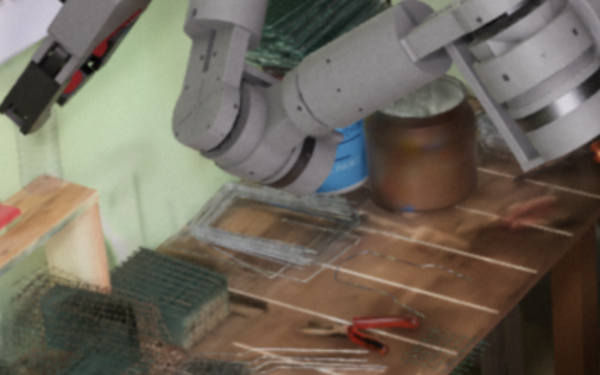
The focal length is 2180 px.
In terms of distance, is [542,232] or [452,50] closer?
[452,50]

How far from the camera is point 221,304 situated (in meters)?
2.528

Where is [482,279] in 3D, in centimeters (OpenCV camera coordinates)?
(21.4, 10.8, 256.5)

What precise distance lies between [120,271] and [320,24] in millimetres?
399

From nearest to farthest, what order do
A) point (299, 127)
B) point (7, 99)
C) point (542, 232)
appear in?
point (299, 127) → point (7, 99) → point (542, 232)

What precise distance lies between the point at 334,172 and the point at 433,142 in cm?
15.6

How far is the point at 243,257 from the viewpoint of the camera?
2656mm

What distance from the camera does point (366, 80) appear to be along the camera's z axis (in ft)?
6.200

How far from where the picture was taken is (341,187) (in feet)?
9.059

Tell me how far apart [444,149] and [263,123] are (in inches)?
27.87

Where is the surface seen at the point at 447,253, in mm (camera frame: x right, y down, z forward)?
(177, 79, 2622)

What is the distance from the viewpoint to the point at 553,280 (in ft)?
9.574

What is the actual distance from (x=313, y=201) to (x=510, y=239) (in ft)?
0.842

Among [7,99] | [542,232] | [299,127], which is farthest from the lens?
[542,232]

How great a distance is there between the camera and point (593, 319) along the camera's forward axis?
2955mm

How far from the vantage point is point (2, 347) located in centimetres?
246.5

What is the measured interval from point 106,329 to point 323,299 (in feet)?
0.885

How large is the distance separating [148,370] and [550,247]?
0.536 meters

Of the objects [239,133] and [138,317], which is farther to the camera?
[138,317]

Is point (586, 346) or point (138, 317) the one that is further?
point (586, 346)

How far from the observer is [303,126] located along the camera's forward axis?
6.415 ft

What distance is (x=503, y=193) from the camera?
2.733m

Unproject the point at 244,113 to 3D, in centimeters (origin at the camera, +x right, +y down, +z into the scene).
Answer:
(-5.0, -6.7, 198.1)
